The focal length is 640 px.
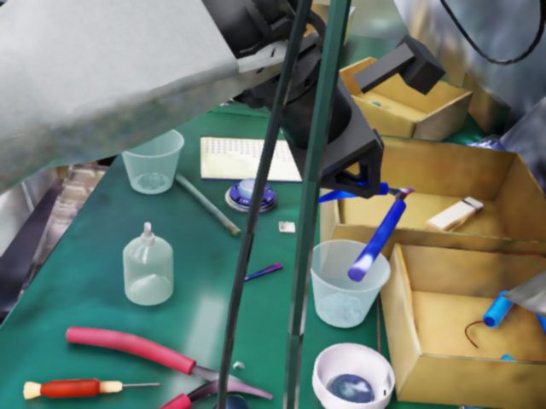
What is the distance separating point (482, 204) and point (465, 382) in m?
0.312

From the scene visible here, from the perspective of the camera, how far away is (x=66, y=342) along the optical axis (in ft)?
1.822

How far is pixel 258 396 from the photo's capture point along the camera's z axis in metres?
0.523

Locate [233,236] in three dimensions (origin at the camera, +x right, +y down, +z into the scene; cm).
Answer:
(-4.3, 3.5, 70.3)

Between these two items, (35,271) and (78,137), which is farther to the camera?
(35,271)

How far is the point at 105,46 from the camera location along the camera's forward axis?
35.8cm

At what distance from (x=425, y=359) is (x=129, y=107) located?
30.1 centimetres

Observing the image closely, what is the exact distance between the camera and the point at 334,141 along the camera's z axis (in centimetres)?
50.9

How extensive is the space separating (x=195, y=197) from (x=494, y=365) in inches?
15.26

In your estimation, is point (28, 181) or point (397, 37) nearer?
point (397, 37)

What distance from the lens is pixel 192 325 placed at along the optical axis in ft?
1.920

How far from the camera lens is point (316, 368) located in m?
0.531

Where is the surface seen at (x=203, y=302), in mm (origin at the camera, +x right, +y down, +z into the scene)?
(-66, 93, 612)

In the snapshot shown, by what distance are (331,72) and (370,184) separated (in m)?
0.472

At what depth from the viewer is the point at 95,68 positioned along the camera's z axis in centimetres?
35.3

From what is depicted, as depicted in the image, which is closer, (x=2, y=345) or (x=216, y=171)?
(x=2, y=345)

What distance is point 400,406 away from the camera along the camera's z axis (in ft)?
1.730
